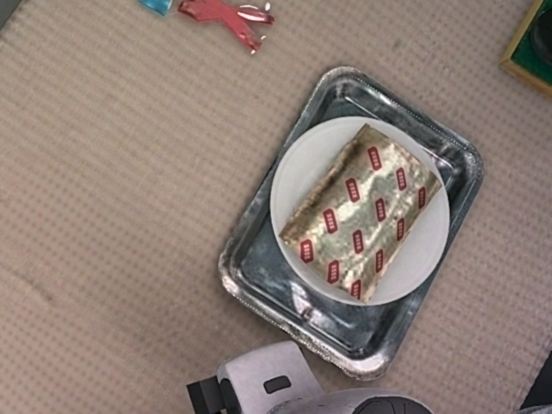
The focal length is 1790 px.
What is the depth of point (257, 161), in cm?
172.9
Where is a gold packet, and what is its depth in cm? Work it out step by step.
Pixel: (372, 183)
Opposite edges: (319, 276), (404, 148)
Apparent span = sqrt((404 - 319)^2 + (276 - 148)^2) = 154 px
Actual span ≈ 15.5 cm
Distance = focal length * actual span / apparent span = 1790 * 15.5 / 154 = 180.2 cm
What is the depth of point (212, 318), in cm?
168.7
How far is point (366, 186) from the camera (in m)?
1.707
